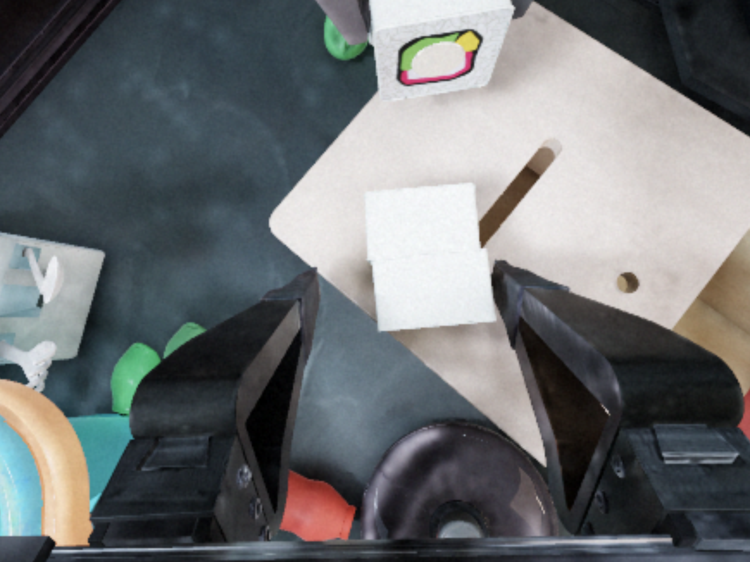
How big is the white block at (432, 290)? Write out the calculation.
Actual size ≈ 3.5 cm
Endpoints: (376, 296), (491, 284)
Size in pixels = √((491 − 376)² + (296 − 284)²) = 116 px
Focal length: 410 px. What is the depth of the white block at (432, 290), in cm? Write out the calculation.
Distance from the camera = focal length × actual size ÷ size in pixels = 410 × 3.5 ÷ 116 = 12.4 cm
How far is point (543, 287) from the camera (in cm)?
11.7
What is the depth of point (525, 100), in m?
0.171
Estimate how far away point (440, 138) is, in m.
0.171
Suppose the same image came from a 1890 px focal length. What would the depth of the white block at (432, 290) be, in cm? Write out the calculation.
Distance from the camera = focal length × actual size ÷ size in pixels = 1890 × 3.5 ÷ 116 = 57.0 cm
